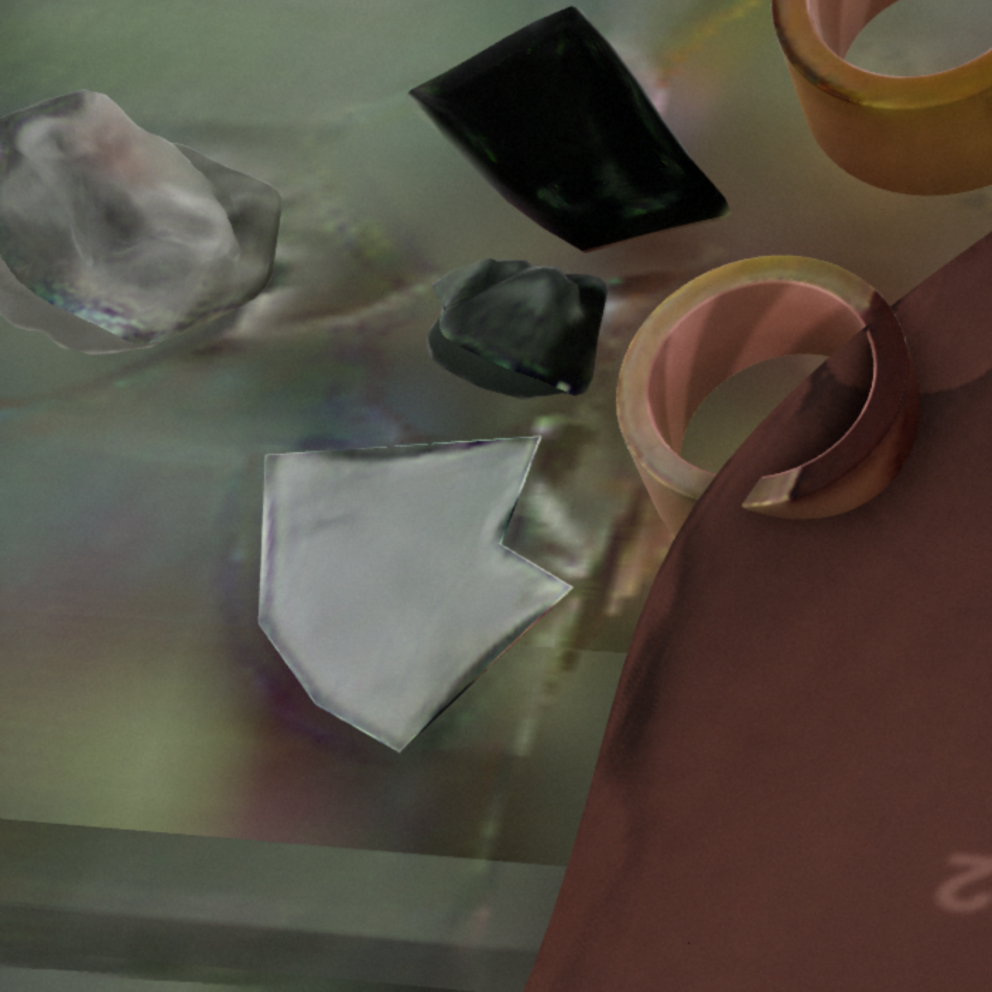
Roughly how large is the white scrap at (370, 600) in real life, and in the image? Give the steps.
True size: about 11.1 cm
Edge pixels: (258, 608), (572, 587)
Apparent size = sqrt((572 - 258)^2 + (608 - 587)^2) = 315 px
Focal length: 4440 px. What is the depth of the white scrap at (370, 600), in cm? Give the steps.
Depth = focal length * true size / apparent size = 4440 * 11.1 / 315 = 156.5 cm
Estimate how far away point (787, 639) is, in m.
1.45
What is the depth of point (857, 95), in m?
1.52
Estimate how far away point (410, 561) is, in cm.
152.1
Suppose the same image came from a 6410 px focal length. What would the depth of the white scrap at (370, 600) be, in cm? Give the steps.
Depth = focal length * true size / apparent size = 6410 * 11.1 / 315 = 225.9 cm
